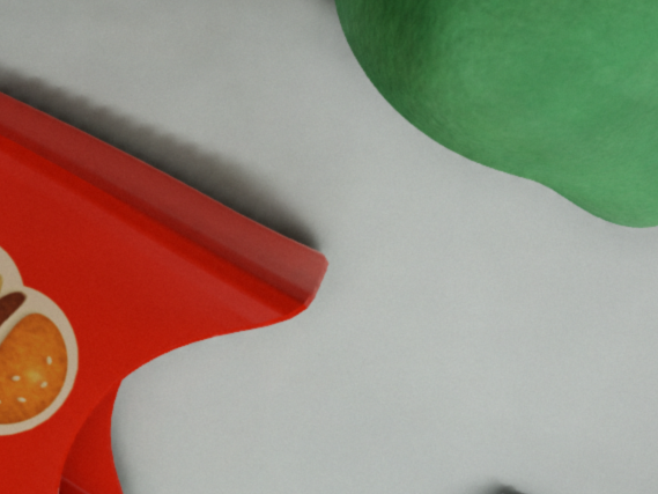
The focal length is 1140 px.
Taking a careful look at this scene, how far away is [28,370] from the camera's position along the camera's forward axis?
0.19m

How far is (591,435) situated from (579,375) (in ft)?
0.05

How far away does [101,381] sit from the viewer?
19.1cm

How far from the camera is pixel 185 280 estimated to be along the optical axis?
183 millimetres

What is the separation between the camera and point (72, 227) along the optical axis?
18.4 centimetres

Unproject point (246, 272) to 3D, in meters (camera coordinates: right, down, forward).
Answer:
(-0.013, 0.004, 0.184)

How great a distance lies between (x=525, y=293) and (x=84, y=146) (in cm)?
9.0

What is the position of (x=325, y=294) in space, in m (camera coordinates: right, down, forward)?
(-0.001, 0.009, 0.223)

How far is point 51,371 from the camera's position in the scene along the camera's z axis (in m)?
0.19

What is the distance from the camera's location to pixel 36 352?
0.19 metres

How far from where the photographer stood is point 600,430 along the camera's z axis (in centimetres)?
24.2

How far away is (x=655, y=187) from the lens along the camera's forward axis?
6.85 inches

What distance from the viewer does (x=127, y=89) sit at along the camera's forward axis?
20.2 centimetres

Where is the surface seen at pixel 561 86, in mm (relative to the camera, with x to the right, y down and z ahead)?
(29, -20, 140)
